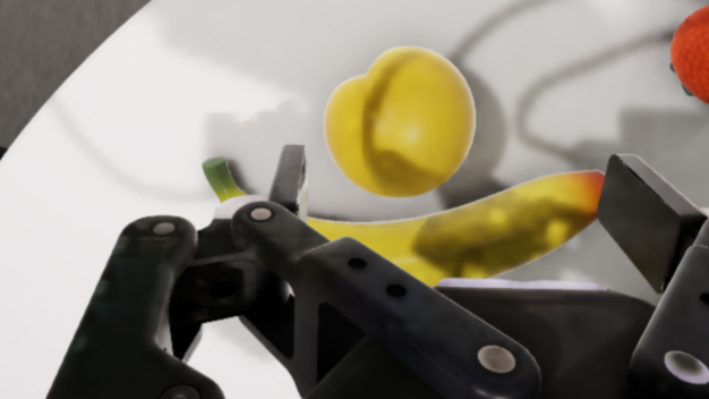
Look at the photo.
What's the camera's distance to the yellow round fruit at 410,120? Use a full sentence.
The camera depth at the yellow round fruit at 410,120 is 200 mm.
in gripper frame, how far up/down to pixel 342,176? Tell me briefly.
Go 47 mm down.
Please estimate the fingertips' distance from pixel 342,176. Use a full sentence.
Measured at the fingertips, my distance to pixel 342,176 is 99 mm.
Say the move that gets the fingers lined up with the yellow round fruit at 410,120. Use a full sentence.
The horizontal and vertical correction to target the yellow round fruit at 410,120 is 8 mm left and 1 mm up.
